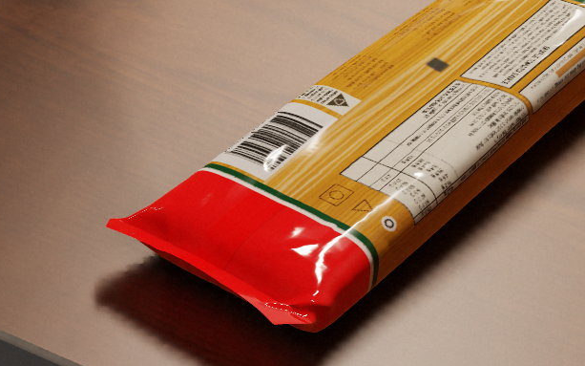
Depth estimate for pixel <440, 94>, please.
approx. 80.5 centimeters

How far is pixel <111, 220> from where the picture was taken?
approx. 74.7 centimeters

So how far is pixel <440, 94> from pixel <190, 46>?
approx. 13.7 centimeters

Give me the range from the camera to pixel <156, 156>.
approx. 82.1 centimeters

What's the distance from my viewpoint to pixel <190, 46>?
approx. 89.2 centimeters

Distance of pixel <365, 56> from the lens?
approx. 82.4 centimeters

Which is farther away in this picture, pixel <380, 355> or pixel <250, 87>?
pixel <250, 87>

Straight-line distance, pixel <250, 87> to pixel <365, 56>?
approx. 6.4 centimeters

